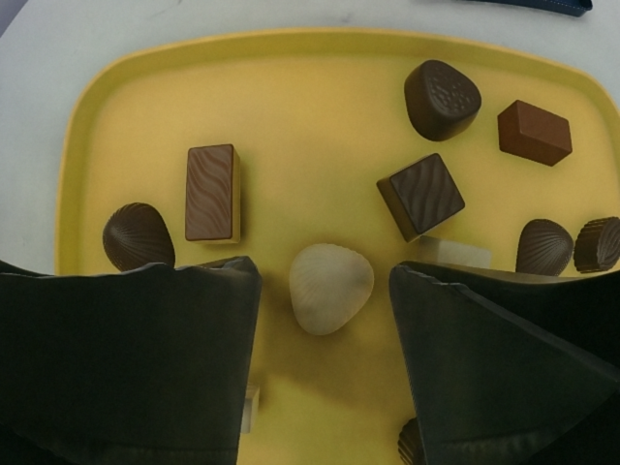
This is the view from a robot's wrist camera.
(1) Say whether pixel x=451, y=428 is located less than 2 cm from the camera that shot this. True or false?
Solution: False.
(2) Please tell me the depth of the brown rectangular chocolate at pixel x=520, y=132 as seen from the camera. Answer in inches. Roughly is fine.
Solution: 4 in.
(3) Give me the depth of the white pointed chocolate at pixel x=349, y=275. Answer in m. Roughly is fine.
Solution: 0.10 m.
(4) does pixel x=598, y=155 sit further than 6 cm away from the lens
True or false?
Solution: True.
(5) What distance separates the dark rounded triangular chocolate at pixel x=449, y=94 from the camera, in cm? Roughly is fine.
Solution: 11 cm.
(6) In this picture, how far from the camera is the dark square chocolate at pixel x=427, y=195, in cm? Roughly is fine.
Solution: 11 cm.
